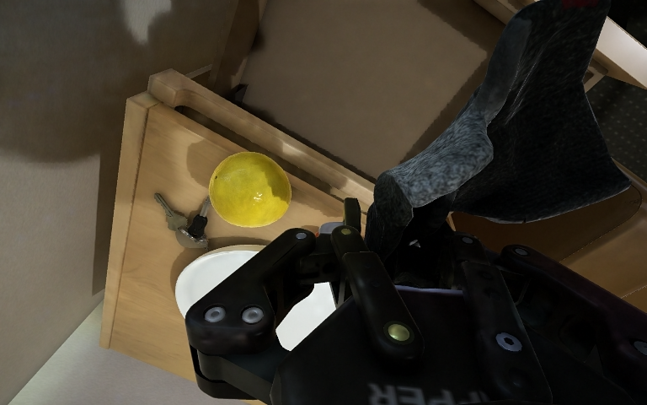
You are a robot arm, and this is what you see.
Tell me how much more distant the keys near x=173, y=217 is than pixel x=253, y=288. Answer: Approx. 24.2 centimetres
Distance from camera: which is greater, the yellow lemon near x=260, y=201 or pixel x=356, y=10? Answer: Pixel x=356, y=10
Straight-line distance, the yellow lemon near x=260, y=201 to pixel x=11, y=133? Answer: Approx. 27.8 centimetres
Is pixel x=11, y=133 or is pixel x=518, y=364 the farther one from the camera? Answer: Pixel x=11, y=133
